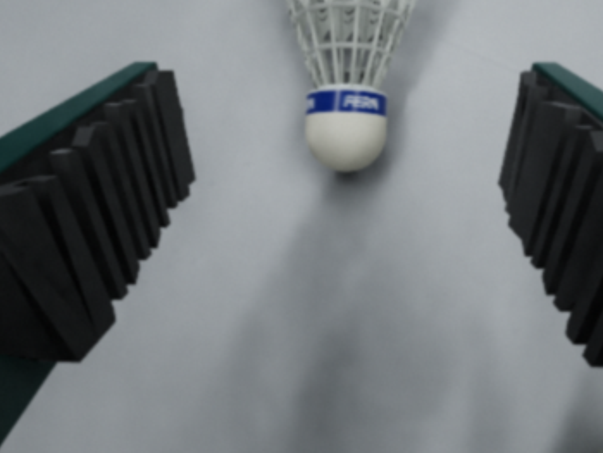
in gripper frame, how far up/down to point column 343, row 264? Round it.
Down 6 cm

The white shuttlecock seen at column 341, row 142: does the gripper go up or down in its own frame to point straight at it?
Down

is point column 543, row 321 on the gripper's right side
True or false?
True

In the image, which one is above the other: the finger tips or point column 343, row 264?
The finger tips

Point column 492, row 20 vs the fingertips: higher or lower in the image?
Higher

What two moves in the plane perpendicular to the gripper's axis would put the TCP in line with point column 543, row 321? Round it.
Right 6 cm, down 7 cm

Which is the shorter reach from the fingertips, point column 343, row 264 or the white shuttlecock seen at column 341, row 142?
The white shuttlecock seen at column 341, row 142

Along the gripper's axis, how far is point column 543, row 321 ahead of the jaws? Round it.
2 cm

